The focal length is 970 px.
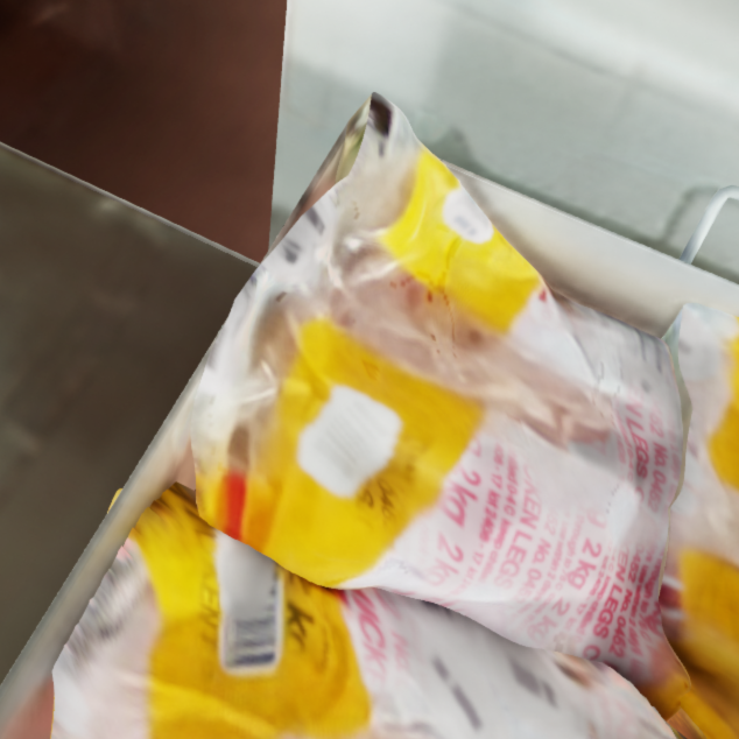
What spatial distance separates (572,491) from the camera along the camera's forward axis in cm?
35.9

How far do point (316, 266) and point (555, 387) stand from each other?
109 millimetres

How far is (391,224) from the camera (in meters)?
0.383

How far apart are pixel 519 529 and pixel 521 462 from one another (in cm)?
2.7

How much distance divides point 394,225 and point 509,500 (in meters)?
0.118

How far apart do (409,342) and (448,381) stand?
2.3cm

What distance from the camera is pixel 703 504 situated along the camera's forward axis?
36.9 centimetres

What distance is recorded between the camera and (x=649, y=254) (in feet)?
1.313

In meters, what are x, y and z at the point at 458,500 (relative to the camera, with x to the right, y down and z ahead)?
(0.033, 0.048, 0.349)

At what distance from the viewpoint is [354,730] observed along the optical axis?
0.313 m

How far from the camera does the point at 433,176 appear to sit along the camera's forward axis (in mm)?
394

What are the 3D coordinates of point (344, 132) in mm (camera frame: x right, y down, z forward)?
(-10, -100, 408)

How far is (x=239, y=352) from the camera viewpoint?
0.349m

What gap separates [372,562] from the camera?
332mm

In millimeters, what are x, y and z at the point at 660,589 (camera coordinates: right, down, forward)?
(114, 86, 369)

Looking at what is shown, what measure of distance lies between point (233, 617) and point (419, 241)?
0.171 m

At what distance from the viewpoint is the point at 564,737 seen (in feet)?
1.053

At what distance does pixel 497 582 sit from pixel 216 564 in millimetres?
98
